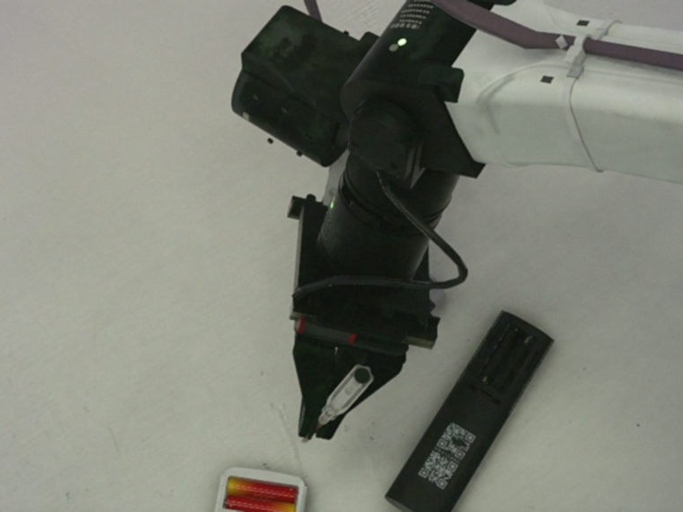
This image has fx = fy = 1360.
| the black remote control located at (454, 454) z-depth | 85.3 cm |
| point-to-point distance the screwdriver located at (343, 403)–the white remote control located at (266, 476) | 15.0 cm |
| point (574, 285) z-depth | 92.4 cm |
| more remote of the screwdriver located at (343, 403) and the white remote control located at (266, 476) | The white remote control |
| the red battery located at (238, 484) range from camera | 84.1 cm |
